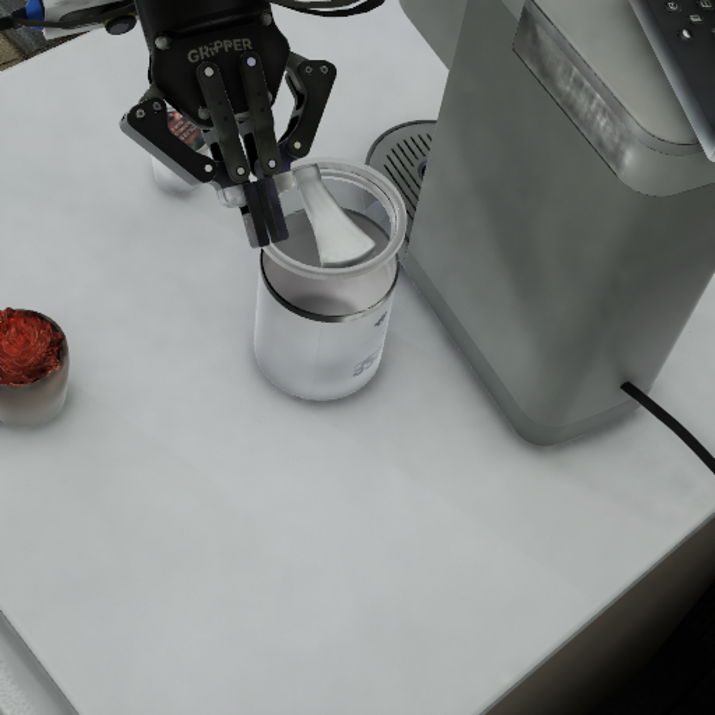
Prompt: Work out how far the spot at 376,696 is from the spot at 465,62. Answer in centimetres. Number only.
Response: 37.1

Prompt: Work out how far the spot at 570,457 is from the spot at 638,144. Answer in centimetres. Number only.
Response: 28.4

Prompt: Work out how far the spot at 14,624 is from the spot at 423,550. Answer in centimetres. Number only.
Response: 24.9

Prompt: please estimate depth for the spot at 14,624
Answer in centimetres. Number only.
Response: 75.3

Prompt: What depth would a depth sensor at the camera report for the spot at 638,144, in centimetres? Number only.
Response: 63.3

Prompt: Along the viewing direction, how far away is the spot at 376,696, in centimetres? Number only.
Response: 75.2

